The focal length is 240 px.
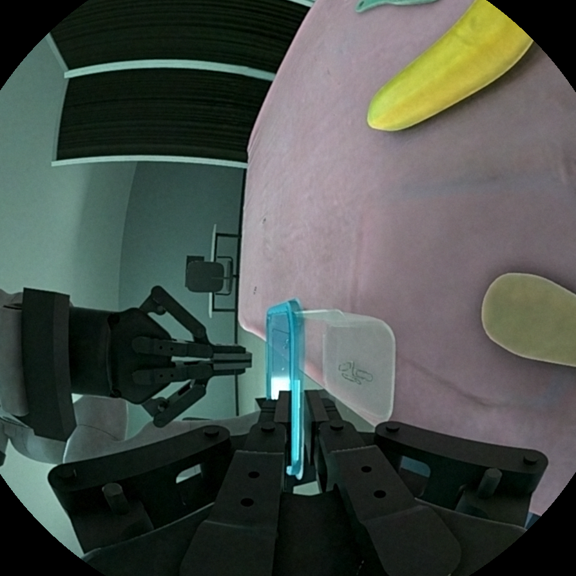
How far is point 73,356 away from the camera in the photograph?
0.11 metres

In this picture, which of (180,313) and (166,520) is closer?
(166,520)

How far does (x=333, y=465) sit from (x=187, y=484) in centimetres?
5.0

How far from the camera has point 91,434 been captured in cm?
24.4

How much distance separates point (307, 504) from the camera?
0.118 ft

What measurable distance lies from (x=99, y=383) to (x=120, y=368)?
2.8 cm

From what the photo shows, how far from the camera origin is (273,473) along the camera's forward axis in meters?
0.04

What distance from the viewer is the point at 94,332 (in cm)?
13.0

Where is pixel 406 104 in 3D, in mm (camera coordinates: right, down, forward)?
(73, -113, 103)

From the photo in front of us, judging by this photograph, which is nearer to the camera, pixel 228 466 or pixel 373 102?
pixel 228 466

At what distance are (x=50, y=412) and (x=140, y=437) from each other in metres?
0.29

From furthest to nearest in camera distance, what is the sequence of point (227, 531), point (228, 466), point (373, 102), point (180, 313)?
point (180, 313) > point (373, 102) > point (228, 466) > point (227, 531)

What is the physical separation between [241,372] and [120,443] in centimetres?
28.7

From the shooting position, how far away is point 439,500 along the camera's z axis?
39 millimetres

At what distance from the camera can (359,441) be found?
60mm

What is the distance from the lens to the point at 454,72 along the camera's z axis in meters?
0.06

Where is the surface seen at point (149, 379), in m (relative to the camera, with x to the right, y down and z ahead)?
(-0.109, 0.072, 0.156)
